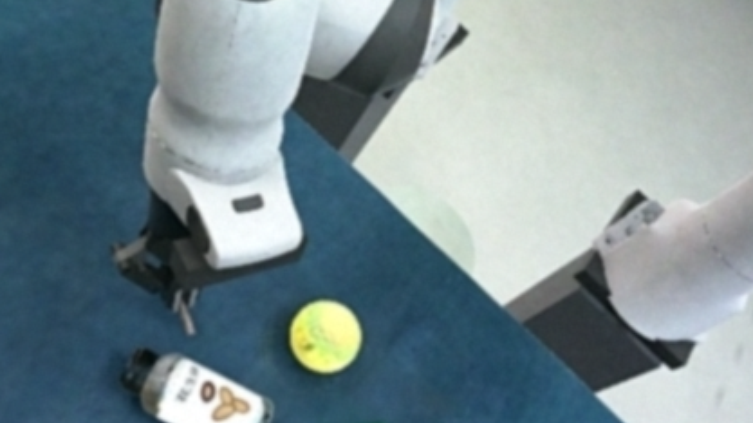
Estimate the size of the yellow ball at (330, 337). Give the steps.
True size ≈ 6.6 cm
Edges: (290, 337), (361, 337)
Size in pixels = 361 - 290 = 71 px
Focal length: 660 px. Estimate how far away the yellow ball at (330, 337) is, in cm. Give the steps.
Distance from the camera = focal length * true size / size in pixels = 660 * 6.6 / 71 = 61.4 cm
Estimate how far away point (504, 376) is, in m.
0.738
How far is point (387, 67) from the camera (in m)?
0.435
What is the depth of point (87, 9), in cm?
76.1
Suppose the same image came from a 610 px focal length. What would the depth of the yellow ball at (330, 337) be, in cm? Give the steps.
Distance from the camera = focal length * true size / size in pixels = 610 * 6.6 / 71 = 56.7 cm
